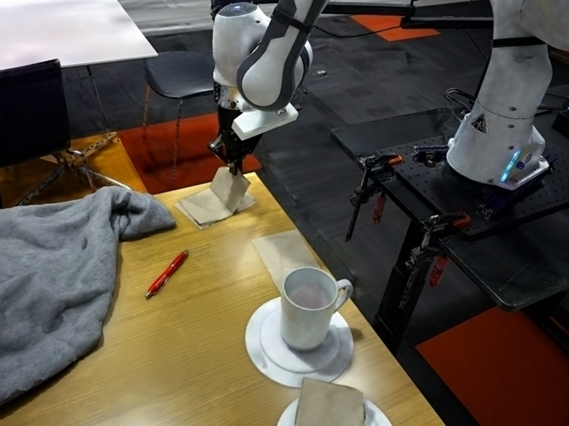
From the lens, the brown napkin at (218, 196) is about 110 cm away.
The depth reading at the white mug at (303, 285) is 81 cm.
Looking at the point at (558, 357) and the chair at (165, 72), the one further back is the chair at (165, 72).
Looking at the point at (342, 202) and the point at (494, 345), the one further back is the point at (342, 202).
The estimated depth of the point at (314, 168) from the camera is 258 cm.
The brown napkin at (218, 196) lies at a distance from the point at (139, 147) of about 163 cm.
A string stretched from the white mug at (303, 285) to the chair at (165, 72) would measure 177 cm.
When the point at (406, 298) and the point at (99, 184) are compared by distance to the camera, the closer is the point at (406, 298).
